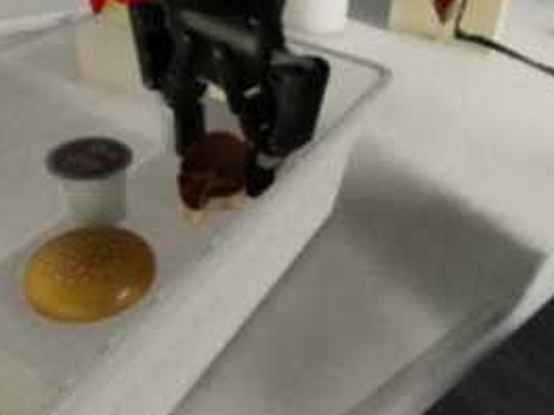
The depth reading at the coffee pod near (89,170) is 369 millimetres.
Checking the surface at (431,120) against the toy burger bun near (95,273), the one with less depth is the toy burger bun near (95,273).
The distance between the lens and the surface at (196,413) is 299 millimetres.
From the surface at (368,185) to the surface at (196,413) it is 230 millimetres.
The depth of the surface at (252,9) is 302 millimetres.
